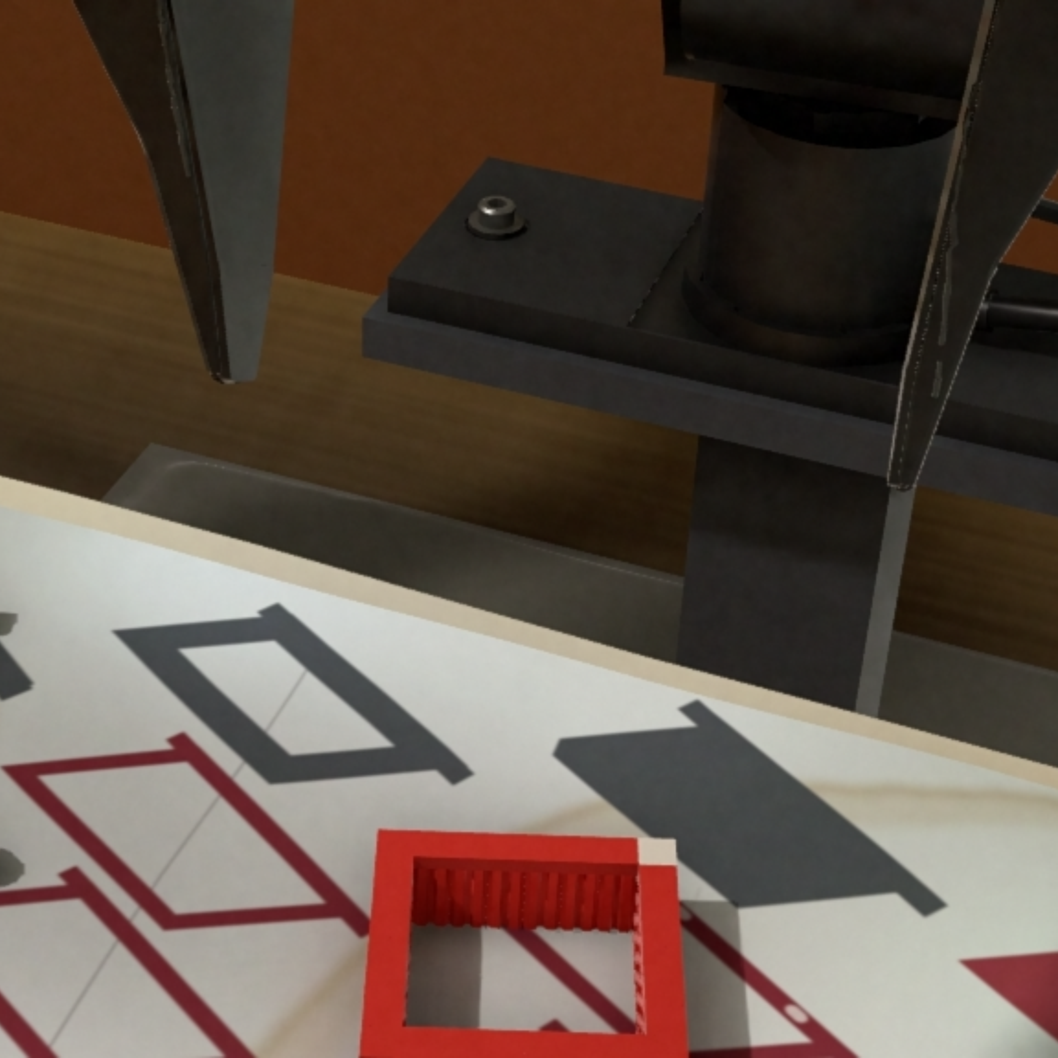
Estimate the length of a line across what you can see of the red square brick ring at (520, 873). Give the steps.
Actual size ≈ 5.5 cm
Opposite edges: (367, 943), (680, 943)
Apparent size = 680 - 367 = 313 px
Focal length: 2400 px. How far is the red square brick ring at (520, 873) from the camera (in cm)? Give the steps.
Depth = focal length * actual size / apparent size = 2400 * 5.5 / 313 = 42.2 cm
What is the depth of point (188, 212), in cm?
28.1
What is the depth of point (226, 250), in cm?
29.0
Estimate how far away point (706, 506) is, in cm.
64.5
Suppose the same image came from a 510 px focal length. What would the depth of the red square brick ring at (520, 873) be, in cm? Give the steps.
Depth = focal length * actual size / apparent size = 510 * 5.5 / 313 = 9.0 cm
